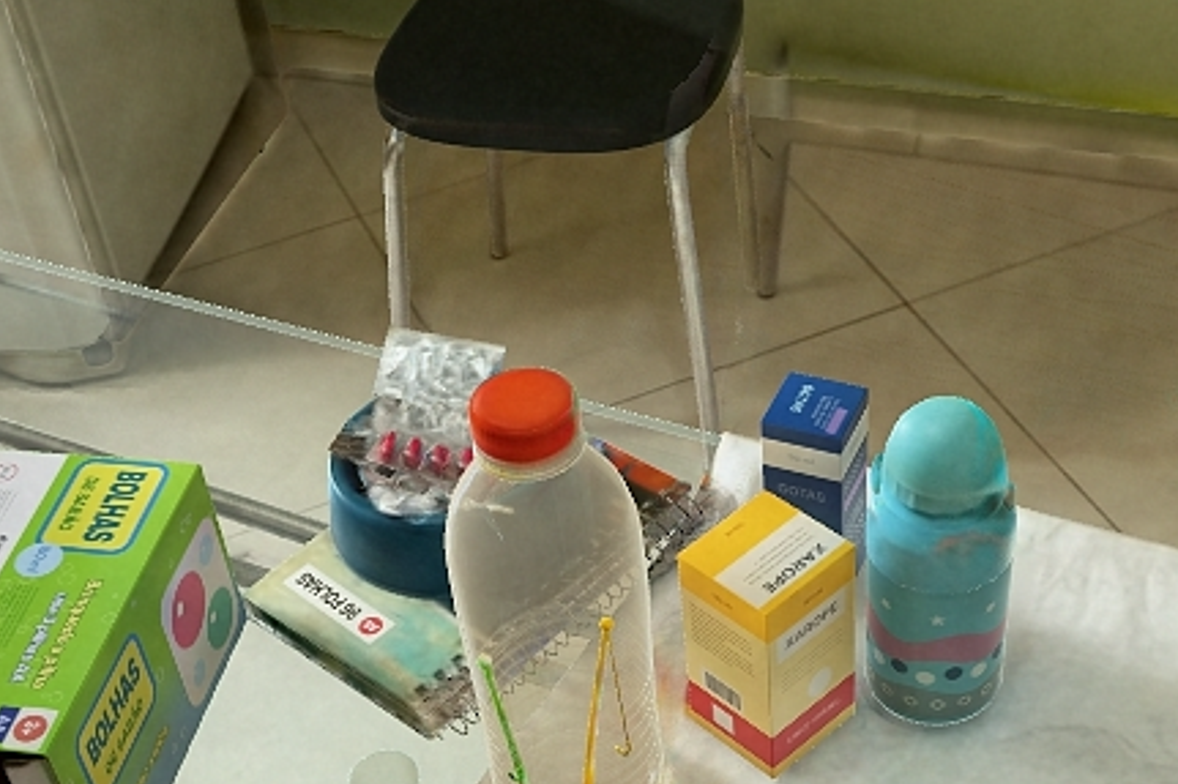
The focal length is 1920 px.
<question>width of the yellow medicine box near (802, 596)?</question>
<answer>7.8 centimeters</answer>
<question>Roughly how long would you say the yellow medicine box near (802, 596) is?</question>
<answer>13.4 centimeters</answer>
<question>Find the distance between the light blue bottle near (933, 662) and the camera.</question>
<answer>87.4 centimeters</answer>
